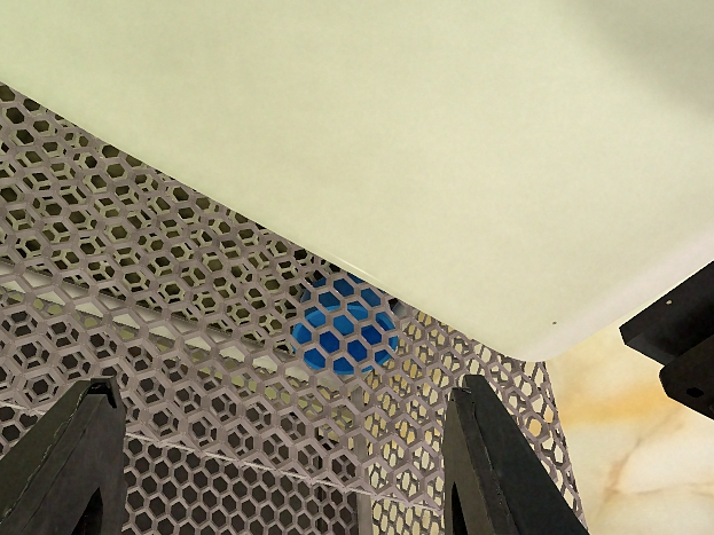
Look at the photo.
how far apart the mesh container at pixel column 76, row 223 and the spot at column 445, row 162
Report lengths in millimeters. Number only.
615
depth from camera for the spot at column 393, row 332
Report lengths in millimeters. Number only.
535
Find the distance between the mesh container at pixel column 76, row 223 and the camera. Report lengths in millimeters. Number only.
764
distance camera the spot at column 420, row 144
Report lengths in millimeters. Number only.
231
